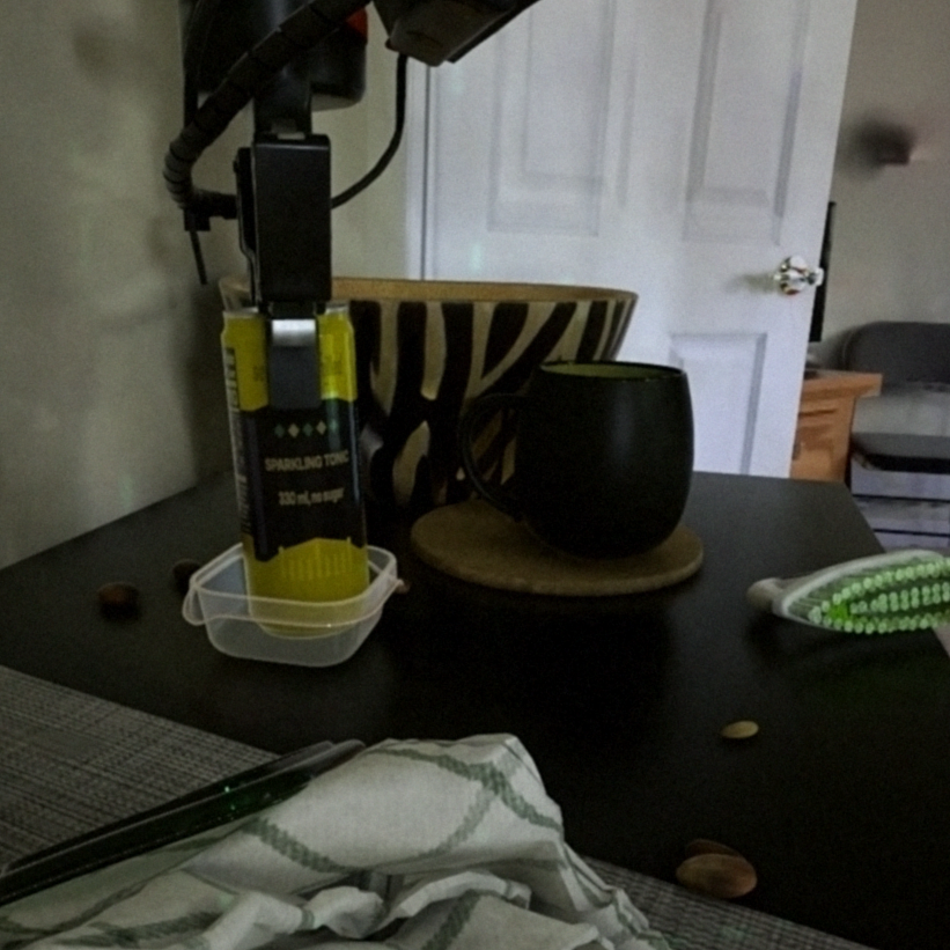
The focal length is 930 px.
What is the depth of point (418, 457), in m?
0.624
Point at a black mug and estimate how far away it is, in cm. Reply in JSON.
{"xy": [586, 470], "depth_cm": 49.7}
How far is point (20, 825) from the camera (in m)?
0.294
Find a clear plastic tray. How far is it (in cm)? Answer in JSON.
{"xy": [240, 613], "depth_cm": 39.7}
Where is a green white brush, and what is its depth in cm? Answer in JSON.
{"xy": [858, 597], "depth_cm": 45.4}
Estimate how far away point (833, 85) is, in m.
1.488
